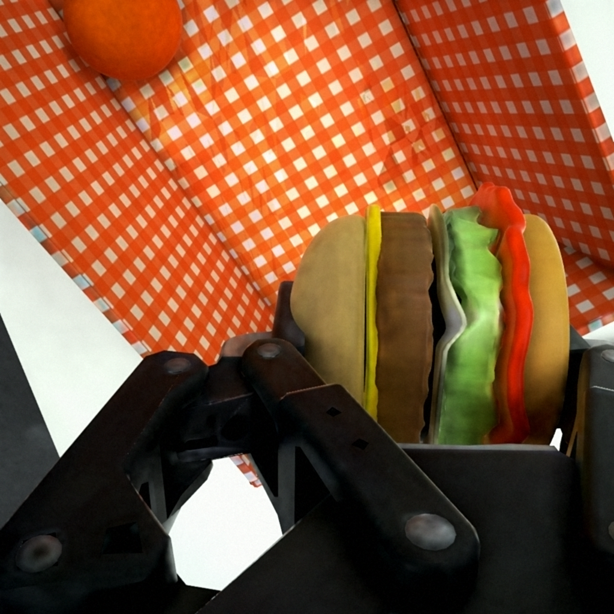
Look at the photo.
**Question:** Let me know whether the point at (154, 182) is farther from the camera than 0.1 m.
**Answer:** Yes

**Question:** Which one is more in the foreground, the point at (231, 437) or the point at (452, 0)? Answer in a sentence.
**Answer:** It's the point at (231, 437).

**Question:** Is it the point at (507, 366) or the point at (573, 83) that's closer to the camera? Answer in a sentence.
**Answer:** That would be the point at (507, 366).

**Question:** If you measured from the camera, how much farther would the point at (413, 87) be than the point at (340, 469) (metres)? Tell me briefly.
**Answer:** Estimated 0.191 m.

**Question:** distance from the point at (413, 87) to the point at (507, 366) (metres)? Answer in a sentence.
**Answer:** The distance is about 0.191 m.

